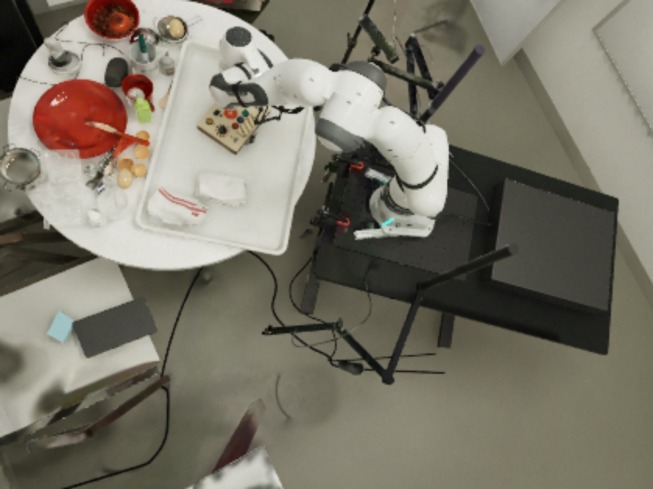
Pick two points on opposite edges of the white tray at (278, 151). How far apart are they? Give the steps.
Actual span ≈ 44.7 cm
Opposite edges: (158, 131), (300, 167)
Span in pixels = √((300 - 158)² + (167 - 131)²) = 146 px
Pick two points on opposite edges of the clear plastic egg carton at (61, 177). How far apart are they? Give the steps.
Actual span ≈ 22.5 cm
Opposite edges: (60, 149), (64, 225)
Span in pixels = √((64 - 60)² + (225 - 149)²) = 76 px
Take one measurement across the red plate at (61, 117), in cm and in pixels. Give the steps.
Actual span ≈ 22.7 cm
Opposite edges: (70, 149), (91, 79)
Span in pixels = √((91 - 70)² + (149 - 79)²) = 73 px
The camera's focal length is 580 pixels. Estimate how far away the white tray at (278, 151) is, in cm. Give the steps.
Distance from the camera = focal length × actual span / span in pixels = 580 × 44.7 / 146 = 177.6 cm
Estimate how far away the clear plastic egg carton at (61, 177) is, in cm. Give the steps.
Distance from the camera = focal length × actual span / span in pixels = 580 × 22.5 / 76 = 171.7 cm
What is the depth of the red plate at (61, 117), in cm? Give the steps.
Distance from the camera = focal length × actual span / span in pixels = 580 × 22.7 / 73 = 180.4 cm
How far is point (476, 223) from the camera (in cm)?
200.0
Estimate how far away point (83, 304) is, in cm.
187.2
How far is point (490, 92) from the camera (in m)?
3.065
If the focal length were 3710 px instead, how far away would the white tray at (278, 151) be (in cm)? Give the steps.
Distance from the camera = focal length × actual span / span in pixels = 3710 × 44.7 / 146 = 1135.9 cm
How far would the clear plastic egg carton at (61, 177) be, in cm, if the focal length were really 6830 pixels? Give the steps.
Distance from the camera = focal length × actual span / span in pixels = 6830 × 22.5 / 76 = 2022.0 cm
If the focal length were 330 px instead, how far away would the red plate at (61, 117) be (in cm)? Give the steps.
Distance from the camera = focal length × actual span / span in pixels = 330 × 22.7 / 73 = 102.6 cm
